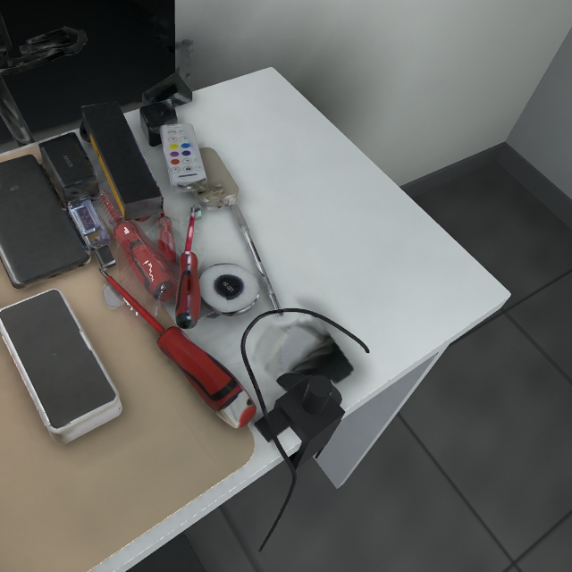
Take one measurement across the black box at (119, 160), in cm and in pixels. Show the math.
Real size ≈ 4.5 cm
Edge pixels: (102, 168), (141, 151)
Size in pixels = √((141 − 102)² + (168 − 151)²) = 43 px
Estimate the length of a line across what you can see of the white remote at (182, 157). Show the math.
Real size ≈ 3.8 cm
Edge pixels: (166, 161), (200, 154)
Size in pixels = √((200 − 166)² + (161 − 154)²) = 35 px
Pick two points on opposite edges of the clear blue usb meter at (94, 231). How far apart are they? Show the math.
Real size ≈ 2.3 cm
Edge pixels: (83, 238), (104, 227)
Size in pixels = √((104 − 83)² + (238 − 227)²) = 24 px
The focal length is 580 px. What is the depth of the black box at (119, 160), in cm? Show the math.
Depth = focal length × real size / size in pixels = 580 × 4.5 / 43 = 60.7 cm
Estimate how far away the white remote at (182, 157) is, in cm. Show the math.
Depth = focal length × real size / size in pixels = 580 × 3.8 / 35 = 63.0 cm
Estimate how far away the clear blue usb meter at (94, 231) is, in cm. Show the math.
Depth = focal length × real size / size in pixels = 580 × 2.3 / 24 = 55.6 cm
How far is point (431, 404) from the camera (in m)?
1.364
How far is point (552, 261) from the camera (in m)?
1.690
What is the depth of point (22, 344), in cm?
48.0
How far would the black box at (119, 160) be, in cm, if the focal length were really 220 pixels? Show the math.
Depth = focal length × real size / size in pixels = 220 × 4.5 / 43 = 23.0 cm
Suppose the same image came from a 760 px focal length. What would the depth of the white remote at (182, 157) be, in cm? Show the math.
Depth = focal length × real size / size in pixels = 760 × 3.8 / 35 = 82.5 cm
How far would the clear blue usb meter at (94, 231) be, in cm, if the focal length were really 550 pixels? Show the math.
Depth = focal length × real size / size in pixels = 550 × 2.3 / 24 = 52.7 cm
